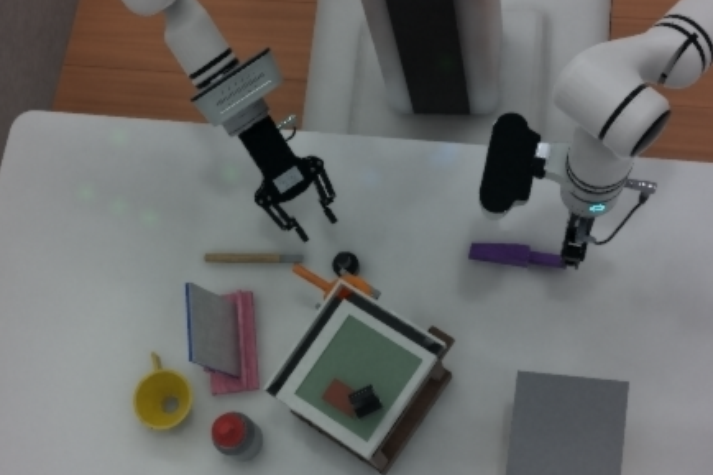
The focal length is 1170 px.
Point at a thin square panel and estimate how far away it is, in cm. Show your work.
Location: (206, 326)
Endpoints: (211, 292), (215, 371)
Size in the image = √((215 − 211)² + (371 − 292)²) = 79 px
True size ≈ 9.5 cm
Distance from the camera = focal length × true size / size in the image = 1170 × 9.5 / 79 = 140.7 cm
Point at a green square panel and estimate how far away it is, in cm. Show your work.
Location: (391, 362)
Endpoints: (330, 418), (385, 337)
Size in the image = √((385 − 330)² + (418 − 337)²) = 98 px
True size ≈ 10.4 cm
Distance from the camera = focal length × true size / size in the image = 1170 × 10.4 / 98 = 124.2 cm
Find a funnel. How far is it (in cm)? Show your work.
Location: (145, 410)
Endpoints: (150, 427), (174, 371)
Size in the image = √((174 − 150)² + (427 − 371)²) = 61 px
True size ≈ 7.2 cm
Distance from the camera = focal length × true size / size in the image = 1170 × 7.2 / 61 = 138.1 cm
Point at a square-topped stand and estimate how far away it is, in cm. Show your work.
Location: (577, 472)
Endpoints: (509, 438), (622, 450)
Size in the image = √((622 − 509)² + (450 − 438)²) = 114 px
True size ≈ 11.0 cm
Distance from the camera = focal length × true size / size in the image = 1170 × 11.0 / 114 = 112.9 cm
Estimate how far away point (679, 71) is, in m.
0.962
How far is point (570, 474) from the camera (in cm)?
116.3
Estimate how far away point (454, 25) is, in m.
1.608
